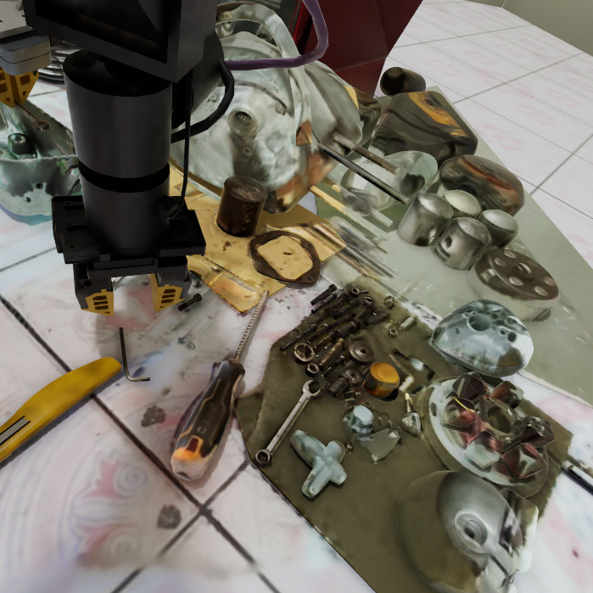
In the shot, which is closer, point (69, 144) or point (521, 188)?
point (69, 144)

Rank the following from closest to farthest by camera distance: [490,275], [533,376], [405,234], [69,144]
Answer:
[69,144] < [533,376] < [490,275] < [405,234]

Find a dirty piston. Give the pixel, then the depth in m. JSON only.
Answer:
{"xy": [243, 217], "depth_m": 0.515}

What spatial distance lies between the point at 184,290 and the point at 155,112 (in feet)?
0.484

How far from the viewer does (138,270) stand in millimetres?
298

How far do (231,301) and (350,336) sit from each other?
0.136 meters

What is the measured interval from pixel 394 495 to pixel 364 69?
30.05 inches

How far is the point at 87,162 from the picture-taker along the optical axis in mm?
245

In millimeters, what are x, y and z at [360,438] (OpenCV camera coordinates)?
(57, 129, 392)

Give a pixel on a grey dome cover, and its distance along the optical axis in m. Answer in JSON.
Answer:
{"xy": [455, 524], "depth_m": 0.312}

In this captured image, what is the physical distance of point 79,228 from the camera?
29.3cm

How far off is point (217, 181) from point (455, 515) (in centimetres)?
45.7

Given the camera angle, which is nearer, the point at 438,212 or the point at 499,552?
the point at 499,552

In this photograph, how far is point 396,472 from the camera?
14.91 inches

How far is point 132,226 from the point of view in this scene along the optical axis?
0.904 ft

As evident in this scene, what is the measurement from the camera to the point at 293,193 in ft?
1.786

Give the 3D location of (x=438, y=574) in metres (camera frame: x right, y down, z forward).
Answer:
(0.101, 0.201, 0.310)

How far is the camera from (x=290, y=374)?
41.6 centimetres

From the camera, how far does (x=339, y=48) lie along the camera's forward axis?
2.397 feet
